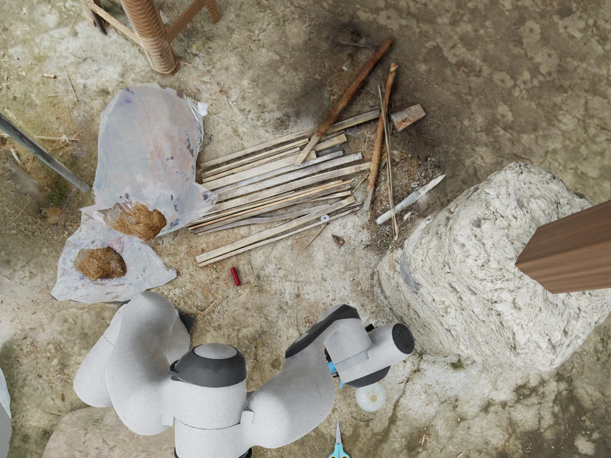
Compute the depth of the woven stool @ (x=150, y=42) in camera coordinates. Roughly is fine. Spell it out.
one hundred thirty-six centimetres

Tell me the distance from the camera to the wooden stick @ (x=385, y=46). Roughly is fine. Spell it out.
one hundred fifty-four centimetres

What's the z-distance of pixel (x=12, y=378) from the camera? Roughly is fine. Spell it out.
one hundred thirty-one centimetres

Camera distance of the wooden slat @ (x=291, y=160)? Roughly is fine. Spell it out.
one hundred forty-six centimetres

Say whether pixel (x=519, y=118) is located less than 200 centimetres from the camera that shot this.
yes

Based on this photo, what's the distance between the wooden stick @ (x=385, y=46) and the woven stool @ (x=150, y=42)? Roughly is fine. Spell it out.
seventy centimetres

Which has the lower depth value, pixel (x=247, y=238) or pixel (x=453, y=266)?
pixel (x=453, y=266)

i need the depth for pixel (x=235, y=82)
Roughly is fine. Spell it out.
one hundred fifty-two centimetres

